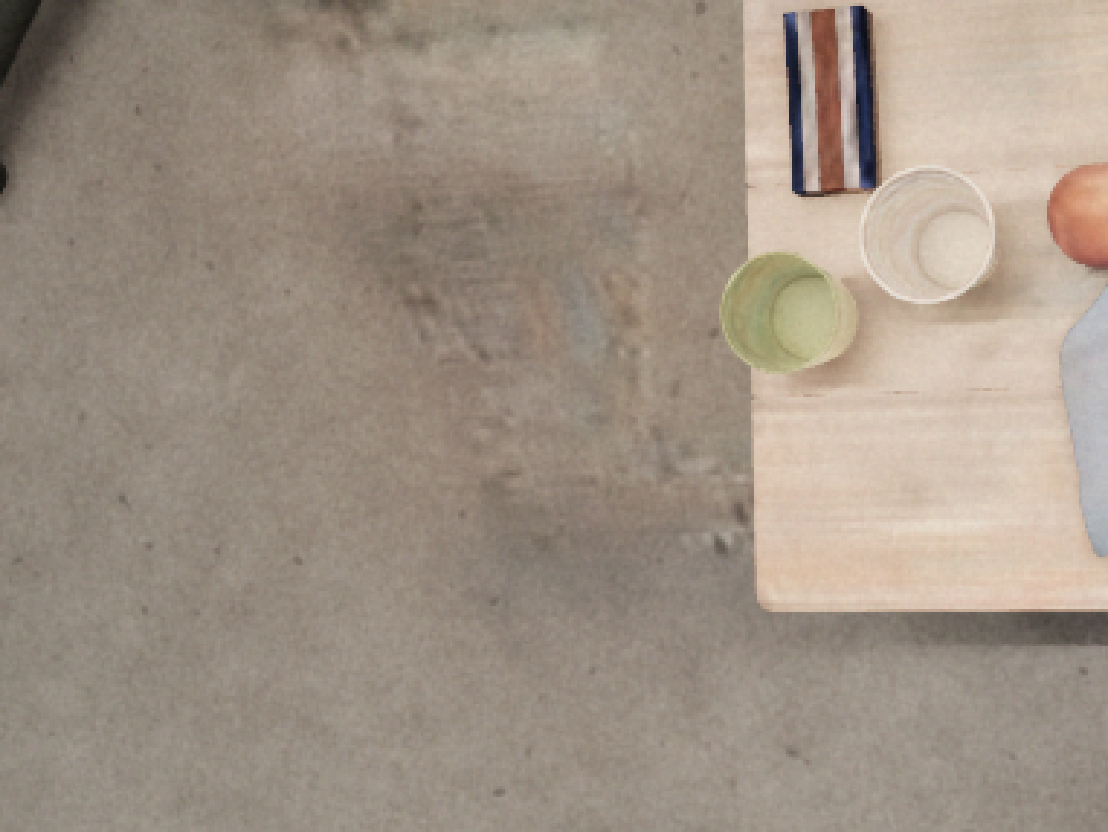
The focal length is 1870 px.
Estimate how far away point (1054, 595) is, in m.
1.259
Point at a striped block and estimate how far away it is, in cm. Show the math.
Pixel: (845, 102)
Edges: (828, 9), (837, 193)
Apparent size = √((837 − 828)² + (193 − 9)²) = 184 px
True size ≈ 12.8 cm
Depth = focal length × true size ÷ apparent size = 1870 × 12.8 ÷ 184 = 130.1 cm
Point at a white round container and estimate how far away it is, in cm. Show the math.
Pixel: (912, 244)
Edges: (910, 168), (943, 301)
Apparent size = √((943 − 910)² + (301 − 168)²) = 137 px
True size ≈ 8.8 cm
Depth = focal length × true size ÷ apparent size = 1870 × 8.8 ÷ 137 = 120.1 cm
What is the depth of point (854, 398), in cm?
130.0
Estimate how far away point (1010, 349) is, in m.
1.275
